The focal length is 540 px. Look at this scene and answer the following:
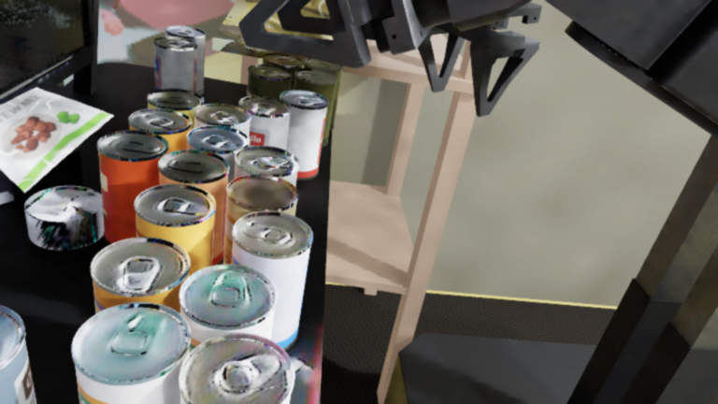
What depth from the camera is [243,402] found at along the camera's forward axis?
24.5cm

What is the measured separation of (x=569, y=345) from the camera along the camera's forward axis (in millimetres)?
1195

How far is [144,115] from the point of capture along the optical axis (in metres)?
0.490

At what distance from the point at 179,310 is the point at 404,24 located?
0.204 metres

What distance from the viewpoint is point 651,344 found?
0.815 meters

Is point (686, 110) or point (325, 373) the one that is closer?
point (686, 110)

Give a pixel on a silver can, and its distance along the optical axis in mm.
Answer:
(47,222), 428 mm

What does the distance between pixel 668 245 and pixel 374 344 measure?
0.854 meters

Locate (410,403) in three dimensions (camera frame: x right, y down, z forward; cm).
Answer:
(9.4, 36.4, 98.1)

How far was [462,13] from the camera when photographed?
28.4cm

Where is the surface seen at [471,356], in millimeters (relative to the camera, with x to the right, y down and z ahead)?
(231, 317, 1112)

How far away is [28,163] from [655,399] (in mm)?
791

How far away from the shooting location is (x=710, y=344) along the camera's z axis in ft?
2.265

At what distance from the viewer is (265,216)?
381 mm

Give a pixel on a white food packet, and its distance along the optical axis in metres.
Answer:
[49, 118], 0.448 metres

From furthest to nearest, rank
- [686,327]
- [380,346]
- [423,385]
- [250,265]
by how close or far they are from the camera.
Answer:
[380,346], [423,385], [686,327], [250,265]

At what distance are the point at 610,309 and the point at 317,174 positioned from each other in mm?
1473

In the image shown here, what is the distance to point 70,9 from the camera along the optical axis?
2.006 feet
